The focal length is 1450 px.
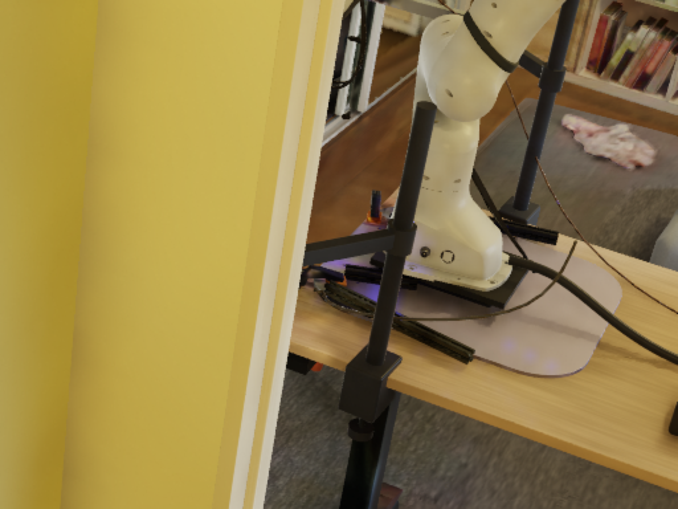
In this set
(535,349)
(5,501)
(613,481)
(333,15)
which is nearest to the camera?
(333,15)

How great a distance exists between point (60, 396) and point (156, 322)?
15.8cm

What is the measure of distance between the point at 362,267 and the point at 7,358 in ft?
3.36

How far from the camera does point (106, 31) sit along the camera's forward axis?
1374 mm

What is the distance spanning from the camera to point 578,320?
2379 millimetres

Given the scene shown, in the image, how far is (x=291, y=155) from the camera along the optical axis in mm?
1377

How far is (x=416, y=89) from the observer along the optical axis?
2330mm

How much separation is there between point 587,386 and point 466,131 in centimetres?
44.2

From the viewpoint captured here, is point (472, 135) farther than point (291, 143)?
Yes

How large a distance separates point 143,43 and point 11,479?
487 millimetres

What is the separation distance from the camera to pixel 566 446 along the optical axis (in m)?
2.09

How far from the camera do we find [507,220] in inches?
102.81

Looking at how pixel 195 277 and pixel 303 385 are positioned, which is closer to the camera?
pixel 195 277

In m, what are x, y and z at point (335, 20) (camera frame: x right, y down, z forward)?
(-0.003, -0.214, 1.332)

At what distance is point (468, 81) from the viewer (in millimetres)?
2159

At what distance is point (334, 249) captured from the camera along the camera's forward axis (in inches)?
78.45

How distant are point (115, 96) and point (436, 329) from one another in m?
1.00

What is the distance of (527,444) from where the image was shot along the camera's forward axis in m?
3.38

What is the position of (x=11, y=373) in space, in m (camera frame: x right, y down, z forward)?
(-0.325, 0.118, 1.444)

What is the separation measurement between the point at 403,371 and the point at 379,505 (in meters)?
0.87

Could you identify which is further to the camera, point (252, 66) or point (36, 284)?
point (36, 284)

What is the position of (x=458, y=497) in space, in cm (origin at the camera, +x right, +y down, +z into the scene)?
(26.1, 52.9, 316.9)

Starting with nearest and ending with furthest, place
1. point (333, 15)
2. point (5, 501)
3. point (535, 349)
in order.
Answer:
1. point (333, 15)
2. point (5, 501)
3. point (535, 349)
